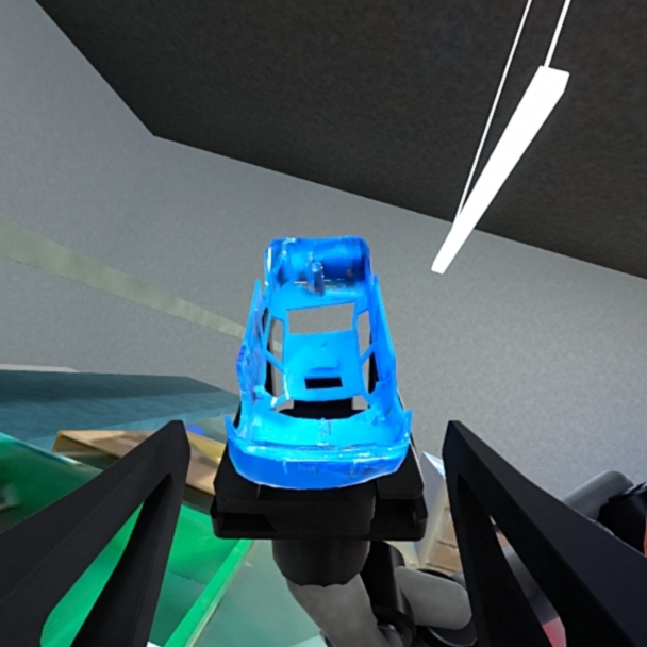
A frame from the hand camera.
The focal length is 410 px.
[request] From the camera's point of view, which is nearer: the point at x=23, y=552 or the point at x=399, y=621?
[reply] The point at x=23, y=552
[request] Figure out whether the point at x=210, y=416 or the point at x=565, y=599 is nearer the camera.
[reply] The point at x=565, y=599
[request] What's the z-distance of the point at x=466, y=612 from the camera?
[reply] 0.245 metres
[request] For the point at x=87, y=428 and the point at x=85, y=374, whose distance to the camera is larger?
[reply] The point at x=85, y=374
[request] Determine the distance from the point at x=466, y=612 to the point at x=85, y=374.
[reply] 1.753 metres
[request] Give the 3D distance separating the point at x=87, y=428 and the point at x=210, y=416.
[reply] 0.814 metres
